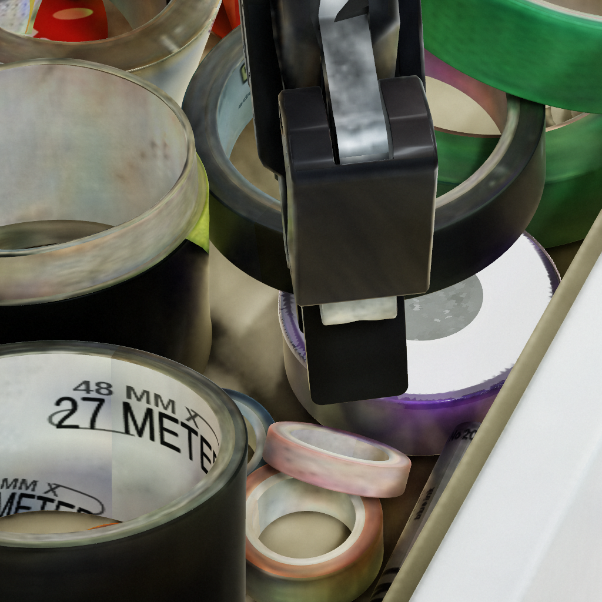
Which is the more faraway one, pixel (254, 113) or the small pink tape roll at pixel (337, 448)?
small pink tape roll at pixel (337, 448)

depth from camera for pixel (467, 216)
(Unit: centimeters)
56.8

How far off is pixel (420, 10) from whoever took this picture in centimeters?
45.0

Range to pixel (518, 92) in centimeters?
58.7

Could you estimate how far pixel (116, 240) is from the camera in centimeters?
53.9

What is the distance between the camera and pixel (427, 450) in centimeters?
57.2

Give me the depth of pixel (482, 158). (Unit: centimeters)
61.3

